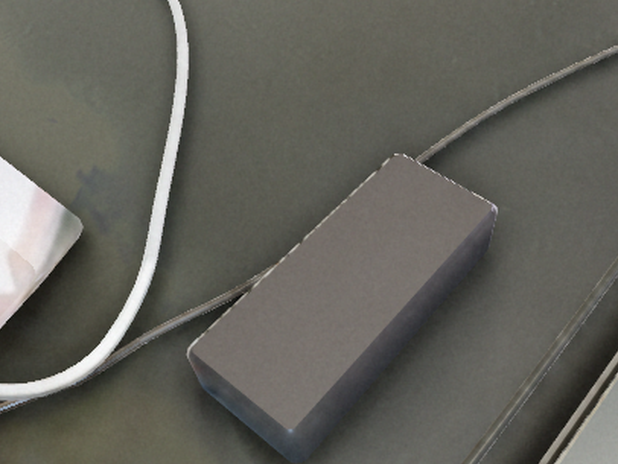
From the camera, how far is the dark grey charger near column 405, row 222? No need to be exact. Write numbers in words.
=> Twenty-three centimetres
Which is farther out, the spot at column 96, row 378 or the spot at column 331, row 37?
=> The spot at column 331, row 37
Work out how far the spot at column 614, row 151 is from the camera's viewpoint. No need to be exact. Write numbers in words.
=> Twenty-seven centimetres
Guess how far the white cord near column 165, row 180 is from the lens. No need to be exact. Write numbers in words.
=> Twenty-seven centimetres
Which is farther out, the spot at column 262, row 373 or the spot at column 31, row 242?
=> The spot at column 31, row 242
